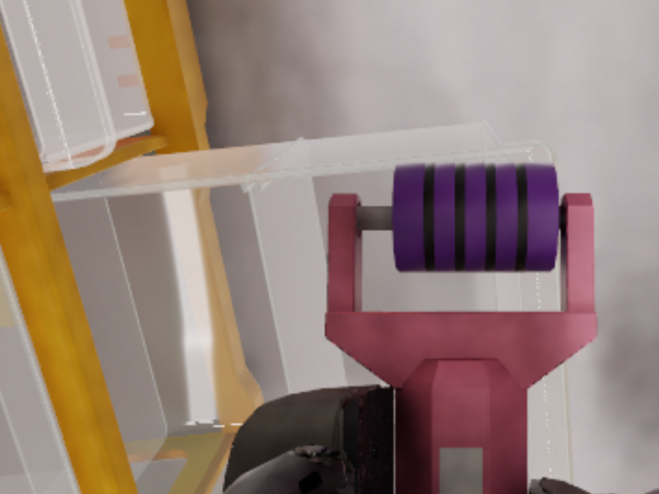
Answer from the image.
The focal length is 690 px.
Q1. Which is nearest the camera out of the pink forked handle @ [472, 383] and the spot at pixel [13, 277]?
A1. pink forked handle @ [472, 383]

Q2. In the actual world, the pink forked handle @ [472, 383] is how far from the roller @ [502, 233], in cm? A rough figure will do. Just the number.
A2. 3

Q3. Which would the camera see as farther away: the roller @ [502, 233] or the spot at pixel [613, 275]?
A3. spot at pixel [613, 275]

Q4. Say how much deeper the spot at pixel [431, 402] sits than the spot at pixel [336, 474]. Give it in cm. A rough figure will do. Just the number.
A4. 3

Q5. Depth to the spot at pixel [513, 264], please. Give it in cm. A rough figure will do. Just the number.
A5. 13

